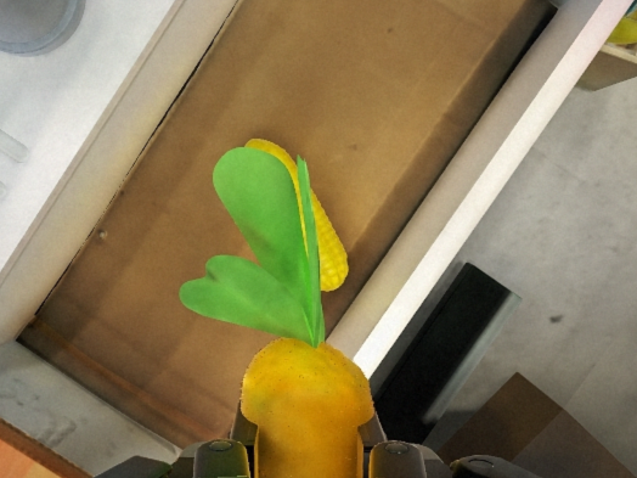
[request] Who is nearer to the camera, the yellow carrot at (286, 395) or pixel (272, 80)?
[reply] The yellow carrot at (286, 395).
[request] How far does pixel (79, 403) lie from the point of view of this shot?
[reply] 31.1 centimetres.
[request] Estimate how far from the lens pixel (443, 349) is.
[reply] 80.2 centimetres.
[request] What's the distance to pixel (565, 211) from the camera position?
[reply] 82.5 centimetres.
[request] At what distance from the camera does pixel (253, 130) appear?
[reply] 32.9 centimetres.
[request] how far the yellow carrot at (286, 395) from pixel (248, 83)
[reply] 22.1 centimetres.
[request] How far away does pixel (450, 144) sit from the point where this was shot?
[reply] 33.1 centimetres.
